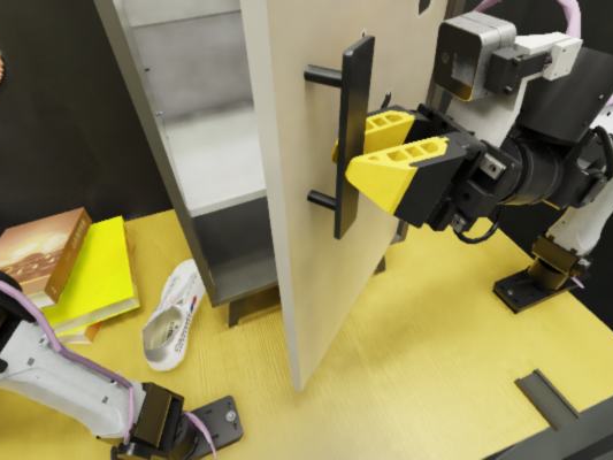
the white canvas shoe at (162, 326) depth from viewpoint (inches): 28.3
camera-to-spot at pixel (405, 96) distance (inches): 16.4
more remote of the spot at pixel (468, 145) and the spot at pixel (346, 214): spot at pixel (346, 214)
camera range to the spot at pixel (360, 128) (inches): 8.9
